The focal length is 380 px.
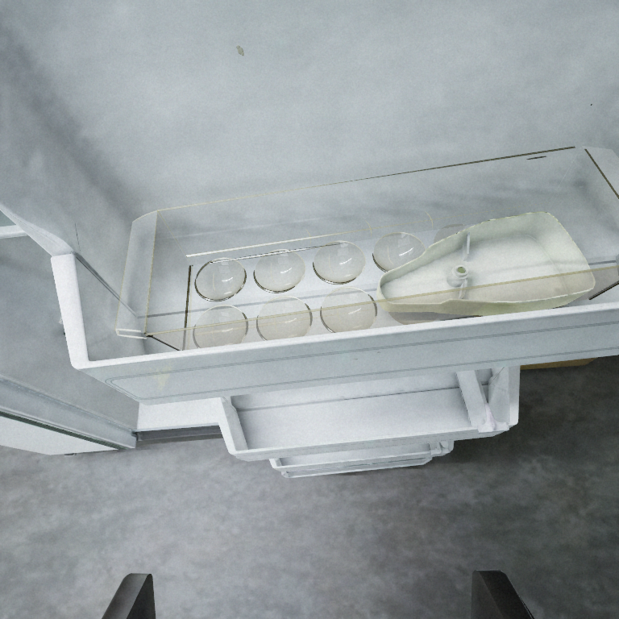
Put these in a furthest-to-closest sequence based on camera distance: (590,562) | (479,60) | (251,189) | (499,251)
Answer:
(590,562)
(251,189)
(499,251)
(479,60)

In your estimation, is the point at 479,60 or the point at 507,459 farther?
the point at 507,459

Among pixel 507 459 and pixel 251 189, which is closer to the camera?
pixel 251 189

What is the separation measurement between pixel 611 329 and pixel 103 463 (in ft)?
5.480

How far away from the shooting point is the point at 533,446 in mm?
1348

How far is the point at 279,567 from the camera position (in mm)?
1250

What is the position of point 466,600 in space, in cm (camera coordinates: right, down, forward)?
(48.4, 89.9, 116.6)

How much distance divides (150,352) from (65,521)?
1493mm

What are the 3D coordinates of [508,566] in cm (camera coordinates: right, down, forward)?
(62.9, 81.2, 119.6)

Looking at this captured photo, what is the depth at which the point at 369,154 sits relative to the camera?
31.3 centimetres

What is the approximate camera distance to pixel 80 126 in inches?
10.65

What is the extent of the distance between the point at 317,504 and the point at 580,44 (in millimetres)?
1384

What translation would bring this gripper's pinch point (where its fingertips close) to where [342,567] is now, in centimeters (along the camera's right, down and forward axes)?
(10.5, 76.4, 112.0)

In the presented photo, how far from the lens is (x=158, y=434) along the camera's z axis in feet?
4.470

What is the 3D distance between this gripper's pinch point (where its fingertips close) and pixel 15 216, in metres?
0.249

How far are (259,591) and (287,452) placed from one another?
3.269 ft

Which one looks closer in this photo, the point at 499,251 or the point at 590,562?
the point at 499,251

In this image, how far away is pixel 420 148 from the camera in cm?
31.2

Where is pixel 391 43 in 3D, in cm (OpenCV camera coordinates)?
(5.2, -16.9, 24.1)

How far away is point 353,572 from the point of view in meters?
1.225

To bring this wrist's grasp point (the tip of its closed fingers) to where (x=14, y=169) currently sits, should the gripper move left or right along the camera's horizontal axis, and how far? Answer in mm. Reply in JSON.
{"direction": "left", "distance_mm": 179}

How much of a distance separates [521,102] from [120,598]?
0.359 m

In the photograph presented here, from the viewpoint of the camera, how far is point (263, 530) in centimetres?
130.3

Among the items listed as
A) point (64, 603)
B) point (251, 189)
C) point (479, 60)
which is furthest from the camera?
point (64, 603)

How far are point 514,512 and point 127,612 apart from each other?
1.507 m

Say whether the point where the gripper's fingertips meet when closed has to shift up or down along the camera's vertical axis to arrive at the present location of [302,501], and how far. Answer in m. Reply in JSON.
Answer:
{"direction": "down", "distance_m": 0.600}

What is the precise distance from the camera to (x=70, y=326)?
0.756ft
